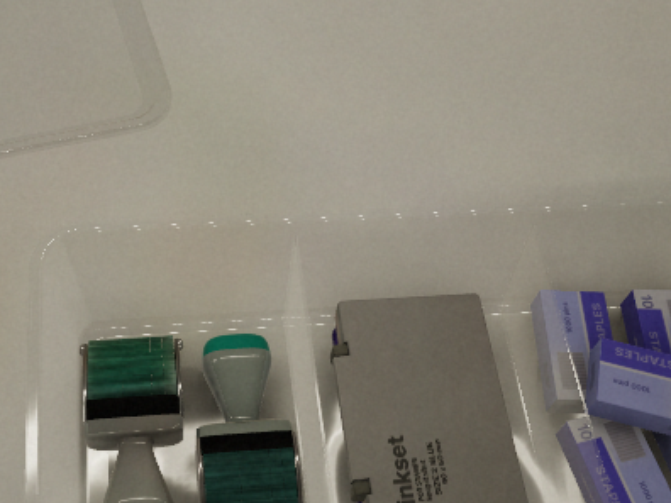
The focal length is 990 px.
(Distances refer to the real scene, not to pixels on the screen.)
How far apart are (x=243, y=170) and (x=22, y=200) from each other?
0.329ft

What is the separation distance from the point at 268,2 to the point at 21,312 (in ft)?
0.698

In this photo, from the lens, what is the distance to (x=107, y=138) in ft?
1.506

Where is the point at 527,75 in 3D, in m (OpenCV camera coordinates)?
(0.097, -0.089, 0.513)

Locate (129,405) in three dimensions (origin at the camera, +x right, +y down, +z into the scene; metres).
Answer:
(-0.076, 0.057, 0.363)

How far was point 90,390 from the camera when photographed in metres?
0.364

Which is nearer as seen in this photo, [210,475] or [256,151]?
[210,475]

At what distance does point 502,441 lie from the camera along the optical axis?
14.73 inches

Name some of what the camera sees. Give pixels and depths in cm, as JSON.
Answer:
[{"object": "teal stamp", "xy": [143, 422], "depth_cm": 36.3}, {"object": "flat grey case", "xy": [449, 431], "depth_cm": 37.3}]

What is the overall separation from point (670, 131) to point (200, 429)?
286mm

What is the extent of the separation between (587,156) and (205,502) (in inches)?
10.04

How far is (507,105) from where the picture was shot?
1.644 feet

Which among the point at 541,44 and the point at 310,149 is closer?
the point at 310,149

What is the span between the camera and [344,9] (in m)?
0.521

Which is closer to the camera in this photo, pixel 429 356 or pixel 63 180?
pixel 429 356

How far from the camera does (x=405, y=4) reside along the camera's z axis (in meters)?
0.529

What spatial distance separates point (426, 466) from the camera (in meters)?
0.365

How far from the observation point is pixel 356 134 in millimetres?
479
